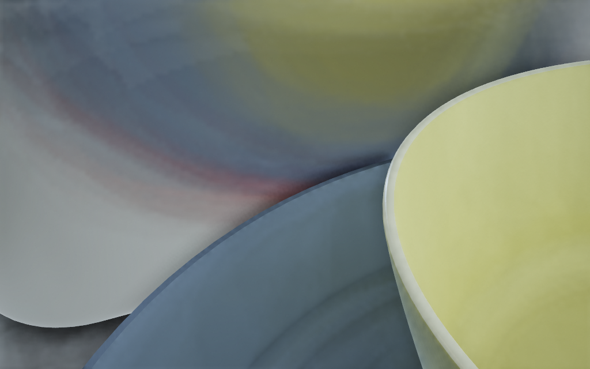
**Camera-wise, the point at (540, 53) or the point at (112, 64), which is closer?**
the point at (112, 64)

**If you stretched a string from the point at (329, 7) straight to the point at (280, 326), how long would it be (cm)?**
6.5 cm

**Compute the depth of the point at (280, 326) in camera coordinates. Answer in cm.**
11.9 cm

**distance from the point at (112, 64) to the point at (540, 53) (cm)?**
9.8 cm

